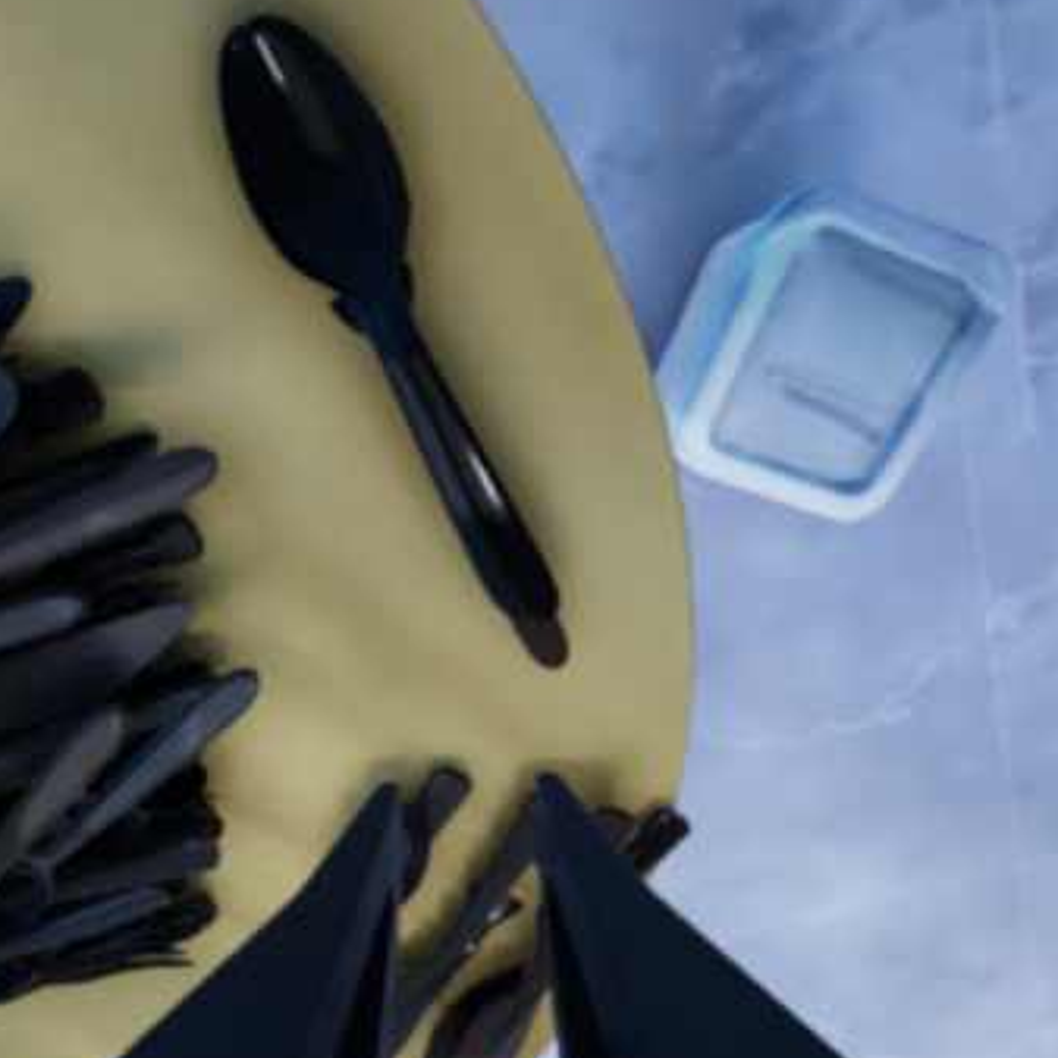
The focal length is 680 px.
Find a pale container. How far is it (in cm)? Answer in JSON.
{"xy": [858, 324], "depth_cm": 59.9}
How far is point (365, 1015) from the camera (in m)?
0.090
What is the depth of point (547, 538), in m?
0.174
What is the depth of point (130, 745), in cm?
20.5
